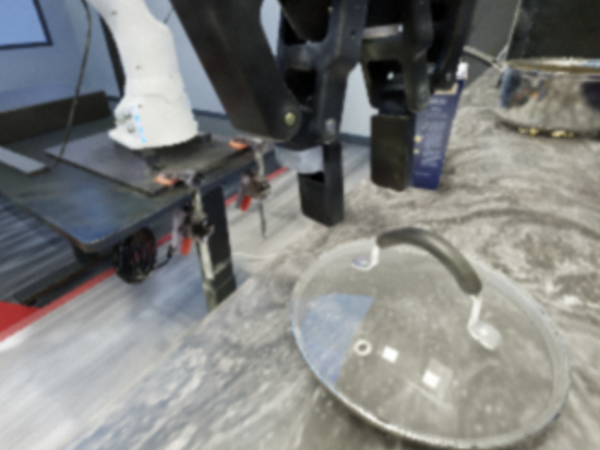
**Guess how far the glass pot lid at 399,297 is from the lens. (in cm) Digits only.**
22.4

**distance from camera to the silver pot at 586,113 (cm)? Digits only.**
51.5

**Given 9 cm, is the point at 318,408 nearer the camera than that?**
No.

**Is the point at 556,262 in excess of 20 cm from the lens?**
Yes.

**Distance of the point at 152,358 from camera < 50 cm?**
No.

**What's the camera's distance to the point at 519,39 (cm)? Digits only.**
80.0

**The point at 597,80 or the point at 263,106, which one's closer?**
point at 263,106

